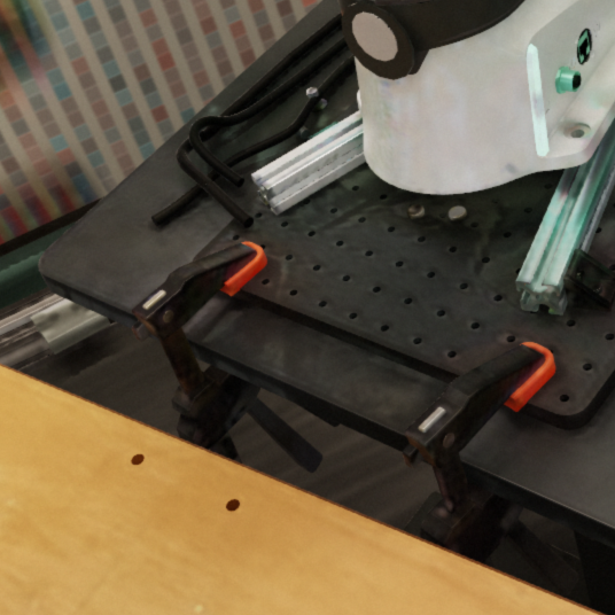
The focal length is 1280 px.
The vector from the surface at [325, 505] to the surface at [514, 65] has a length of 28 cm.
The distance from the camera to the surface at [256, 77] is 107 cm.
Comparing the surface at [28, 30] with the surface at [17, 529], the nearer to the camera is the surface at [17, 529].
